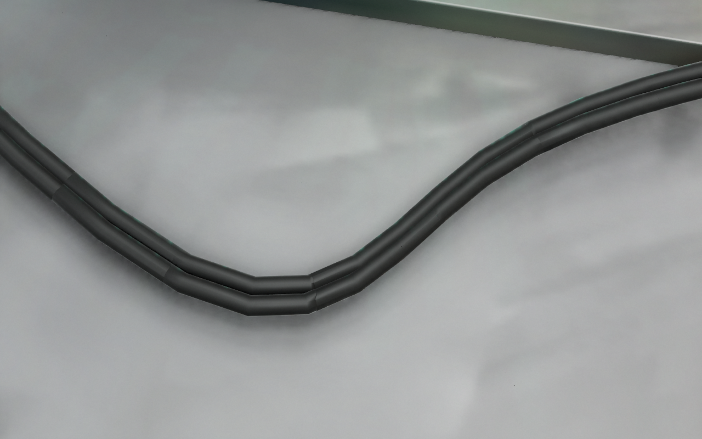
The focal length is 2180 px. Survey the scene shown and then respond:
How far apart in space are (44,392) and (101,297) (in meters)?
0.030

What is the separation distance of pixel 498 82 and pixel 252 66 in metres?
0.068

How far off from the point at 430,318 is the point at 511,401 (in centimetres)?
3.1

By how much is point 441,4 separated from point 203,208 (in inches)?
3.44

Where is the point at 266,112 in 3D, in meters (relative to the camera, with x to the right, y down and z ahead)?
(-0.023, -0.029, 0.596)

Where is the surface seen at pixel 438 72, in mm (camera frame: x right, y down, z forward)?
(24, -41, 604)

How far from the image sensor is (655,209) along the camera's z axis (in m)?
0.585

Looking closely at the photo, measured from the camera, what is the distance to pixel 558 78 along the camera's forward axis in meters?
0.604

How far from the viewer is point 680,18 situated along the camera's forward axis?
599 millimetres

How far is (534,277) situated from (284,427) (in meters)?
0.078

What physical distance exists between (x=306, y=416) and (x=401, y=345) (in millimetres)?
31

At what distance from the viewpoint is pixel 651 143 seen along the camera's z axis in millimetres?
595

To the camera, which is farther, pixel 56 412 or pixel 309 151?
pixel 309 151

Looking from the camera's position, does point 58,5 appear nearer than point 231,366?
No

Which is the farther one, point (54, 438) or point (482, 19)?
point (482, 19)

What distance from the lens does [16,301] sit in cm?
56.6

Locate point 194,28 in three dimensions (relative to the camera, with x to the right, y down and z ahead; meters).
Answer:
(-0.044, -0.053, 0.608)

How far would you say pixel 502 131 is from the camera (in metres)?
0.595

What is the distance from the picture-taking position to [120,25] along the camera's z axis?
0.608 meters

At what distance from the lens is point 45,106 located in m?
0.594

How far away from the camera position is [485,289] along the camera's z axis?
572 mm
